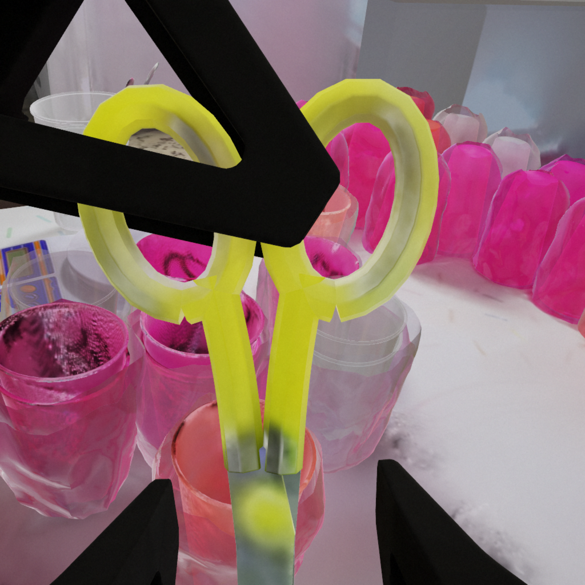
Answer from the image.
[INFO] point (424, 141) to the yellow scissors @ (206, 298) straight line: 2 inches
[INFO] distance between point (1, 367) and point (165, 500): 10 inches
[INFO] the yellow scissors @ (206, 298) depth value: 4 inches
